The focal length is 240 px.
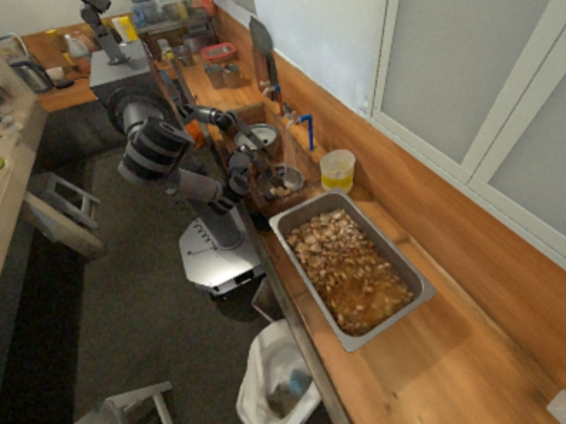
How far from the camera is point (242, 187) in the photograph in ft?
2.934

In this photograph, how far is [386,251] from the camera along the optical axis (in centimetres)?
81.1

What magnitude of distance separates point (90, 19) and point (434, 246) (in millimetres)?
1268

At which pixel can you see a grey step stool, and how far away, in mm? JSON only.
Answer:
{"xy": [44, 188], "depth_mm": 2160}

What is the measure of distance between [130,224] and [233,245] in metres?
1.358

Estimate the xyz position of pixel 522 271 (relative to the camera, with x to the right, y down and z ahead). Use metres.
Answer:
(0.621, 0.152, 0.551)

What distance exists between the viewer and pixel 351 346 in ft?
2.021

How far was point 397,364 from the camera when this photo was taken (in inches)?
26.80

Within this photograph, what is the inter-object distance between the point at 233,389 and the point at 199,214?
1.039 metres

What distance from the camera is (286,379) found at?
105.9 centimetres

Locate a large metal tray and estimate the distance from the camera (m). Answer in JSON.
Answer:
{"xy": [337, 198], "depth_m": 0.979}

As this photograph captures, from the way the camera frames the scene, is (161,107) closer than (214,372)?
Yes

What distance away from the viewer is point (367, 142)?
3.132ft

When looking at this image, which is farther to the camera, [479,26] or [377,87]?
[377,87]

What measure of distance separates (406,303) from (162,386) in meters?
1.475

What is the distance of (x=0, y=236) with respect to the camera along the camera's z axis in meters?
1.443

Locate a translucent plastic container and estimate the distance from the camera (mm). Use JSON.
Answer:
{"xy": [333, 172], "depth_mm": 1029}

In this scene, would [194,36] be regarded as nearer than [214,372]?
No

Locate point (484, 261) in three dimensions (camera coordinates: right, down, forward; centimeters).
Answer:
(60.3, 14.6, 65.1)

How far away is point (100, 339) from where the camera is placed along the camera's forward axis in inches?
70.08
